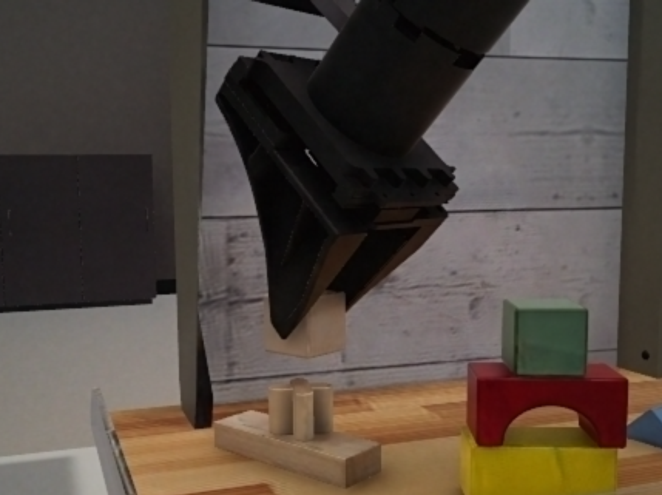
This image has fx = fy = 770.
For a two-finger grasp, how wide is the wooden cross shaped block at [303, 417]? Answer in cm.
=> about 3.3 cm
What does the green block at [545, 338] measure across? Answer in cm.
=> about 3.6 cm
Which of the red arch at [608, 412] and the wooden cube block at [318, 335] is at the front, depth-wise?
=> the red arch
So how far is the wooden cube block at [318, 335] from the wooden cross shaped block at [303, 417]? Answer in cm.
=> about 4.0 cm
